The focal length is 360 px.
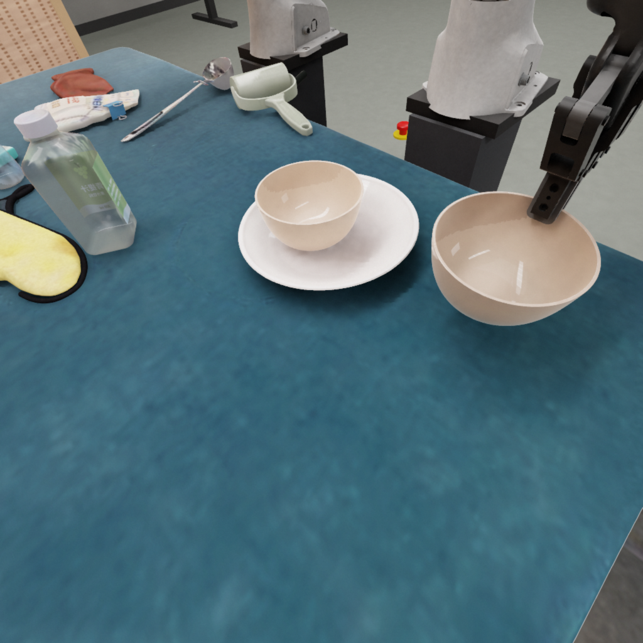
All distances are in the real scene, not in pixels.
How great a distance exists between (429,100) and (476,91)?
0.277 feet

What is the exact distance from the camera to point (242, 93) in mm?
655

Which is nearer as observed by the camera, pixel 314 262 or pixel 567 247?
pixel 567 247

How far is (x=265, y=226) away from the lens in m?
0.44

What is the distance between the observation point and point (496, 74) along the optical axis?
52.4cm

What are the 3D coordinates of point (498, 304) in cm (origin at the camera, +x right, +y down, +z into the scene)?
(12.0, -1.1, 24.2)

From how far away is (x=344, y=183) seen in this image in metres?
0.42

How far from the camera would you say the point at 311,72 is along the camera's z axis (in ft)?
2.81

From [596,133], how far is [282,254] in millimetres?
297

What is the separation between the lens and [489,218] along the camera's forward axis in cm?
31.4

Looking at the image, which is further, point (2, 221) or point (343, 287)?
point (2, 221)

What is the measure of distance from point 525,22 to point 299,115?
0.34m

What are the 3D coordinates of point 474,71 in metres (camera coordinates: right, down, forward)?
(0.225, -0.366, 0.527)

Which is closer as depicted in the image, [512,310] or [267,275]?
[512,310]

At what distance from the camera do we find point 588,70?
0.22 metres

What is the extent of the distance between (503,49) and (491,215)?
1.191 feet

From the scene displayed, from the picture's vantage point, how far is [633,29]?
0.18 m
